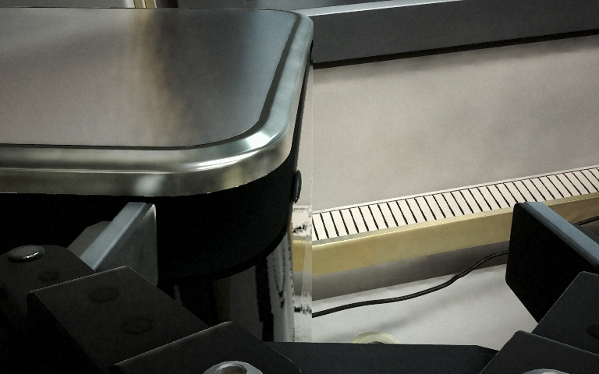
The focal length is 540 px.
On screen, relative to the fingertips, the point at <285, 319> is lower.
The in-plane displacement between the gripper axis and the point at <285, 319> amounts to 12 mm to the left and 39 mm down.
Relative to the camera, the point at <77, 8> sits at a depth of 296 mm.
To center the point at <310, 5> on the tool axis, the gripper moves 3 mm to the right and 80 mm up.
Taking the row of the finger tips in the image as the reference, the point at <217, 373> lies below it.
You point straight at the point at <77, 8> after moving 128 mm to the left and 63 mm up.
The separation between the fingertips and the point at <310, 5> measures 445 mm.
